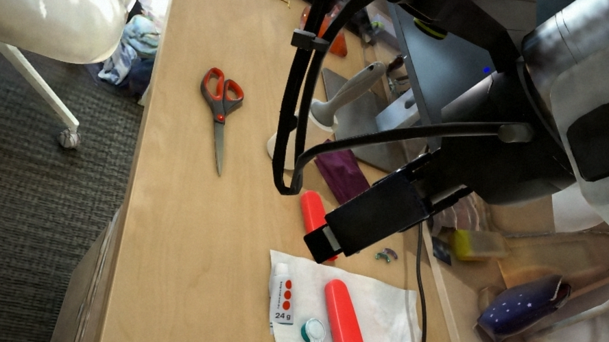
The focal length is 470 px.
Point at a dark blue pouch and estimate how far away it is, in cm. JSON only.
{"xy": [528, 310], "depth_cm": 75.3}
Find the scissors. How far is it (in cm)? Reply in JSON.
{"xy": [221, 103], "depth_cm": 73.1}
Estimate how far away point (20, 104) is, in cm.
139.9
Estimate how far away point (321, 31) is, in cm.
107.6
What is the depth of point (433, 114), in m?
0.781
